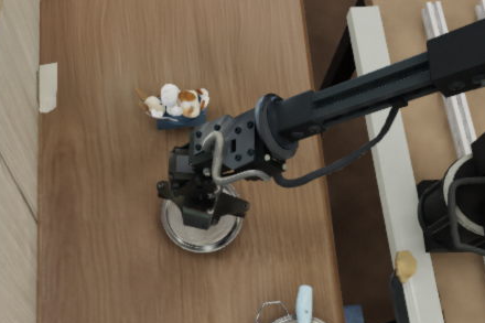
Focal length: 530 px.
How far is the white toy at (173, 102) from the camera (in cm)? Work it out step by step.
True span ≈ 7.7 cm
Edges: (142, 98), (205, 106)
Apparent span = √((205 − 142)² + (106 − 98)²) = 64 px
Distance from the camera = focal length × true span ÷ apparent span = 530 × 7.7 ÷ 64 = 63.8 cm
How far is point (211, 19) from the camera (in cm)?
72.2
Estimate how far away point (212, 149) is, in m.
0.428
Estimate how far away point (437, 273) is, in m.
0.646
